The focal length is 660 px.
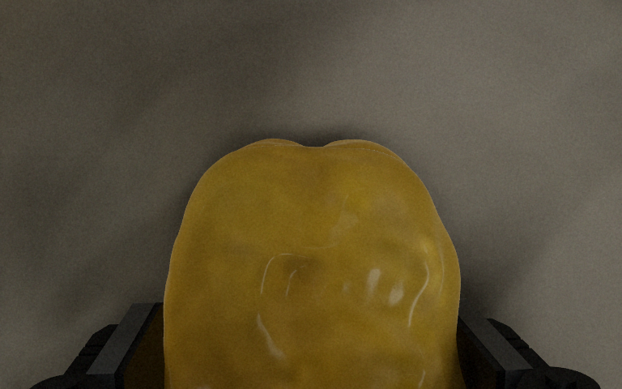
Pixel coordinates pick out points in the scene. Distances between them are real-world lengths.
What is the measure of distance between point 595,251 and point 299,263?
8.8 centimetres

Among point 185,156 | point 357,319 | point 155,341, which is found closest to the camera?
point 357,319

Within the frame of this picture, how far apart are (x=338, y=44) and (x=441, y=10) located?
0.025 meters

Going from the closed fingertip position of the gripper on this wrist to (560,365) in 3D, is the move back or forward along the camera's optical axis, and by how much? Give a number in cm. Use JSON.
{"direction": "forward", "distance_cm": 2.0}

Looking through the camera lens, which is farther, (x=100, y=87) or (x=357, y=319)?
(x=100, y=87)

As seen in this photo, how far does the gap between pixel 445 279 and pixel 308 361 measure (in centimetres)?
2.9

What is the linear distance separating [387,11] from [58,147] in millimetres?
84

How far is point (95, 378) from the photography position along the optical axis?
0.111 metres

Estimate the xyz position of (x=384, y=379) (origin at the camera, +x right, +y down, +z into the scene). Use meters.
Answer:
(0.013, 0.032, 0.113)

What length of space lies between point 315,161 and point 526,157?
0.062 meters

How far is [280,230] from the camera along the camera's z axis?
11.6 centimetres

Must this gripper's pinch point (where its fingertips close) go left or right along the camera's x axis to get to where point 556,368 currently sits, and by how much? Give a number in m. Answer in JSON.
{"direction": "right", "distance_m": 0.042}

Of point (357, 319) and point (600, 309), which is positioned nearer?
point (357, 319)

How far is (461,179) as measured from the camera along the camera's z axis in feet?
0.529

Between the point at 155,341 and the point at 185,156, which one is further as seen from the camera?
the point at 185,156

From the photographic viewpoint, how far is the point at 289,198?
0.392 ft

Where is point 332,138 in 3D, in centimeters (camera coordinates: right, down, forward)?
(0.5, -1.4, 15.9)

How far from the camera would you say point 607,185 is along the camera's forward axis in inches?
6.36

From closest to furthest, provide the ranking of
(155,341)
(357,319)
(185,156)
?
(357,319)
(155,341)
(185,156)

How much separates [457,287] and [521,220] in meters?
0.048

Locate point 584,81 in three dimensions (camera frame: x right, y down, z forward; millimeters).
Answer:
(64, -27, 156)

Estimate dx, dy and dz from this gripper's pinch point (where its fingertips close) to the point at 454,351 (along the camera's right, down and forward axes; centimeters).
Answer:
(2.9, -0.4, -2.7)

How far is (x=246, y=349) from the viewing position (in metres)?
0.114

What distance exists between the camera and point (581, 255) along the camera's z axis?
0.543ft

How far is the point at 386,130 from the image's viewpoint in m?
0.159

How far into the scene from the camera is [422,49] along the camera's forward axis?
0.507 feet

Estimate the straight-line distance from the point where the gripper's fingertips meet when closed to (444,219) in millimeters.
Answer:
46
